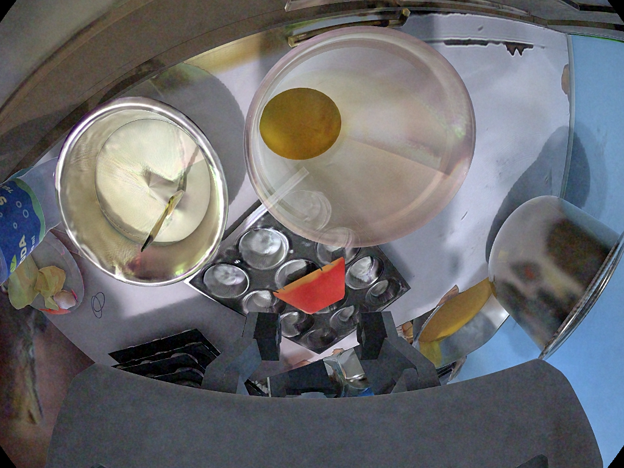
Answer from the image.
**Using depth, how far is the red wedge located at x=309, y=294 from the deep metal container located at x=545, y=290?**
442 mm

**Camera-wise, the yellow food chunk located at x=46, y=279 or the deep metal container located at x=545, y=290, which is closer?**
the yellow food chunk

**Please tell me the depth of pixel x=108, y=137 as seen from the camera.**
233 mm

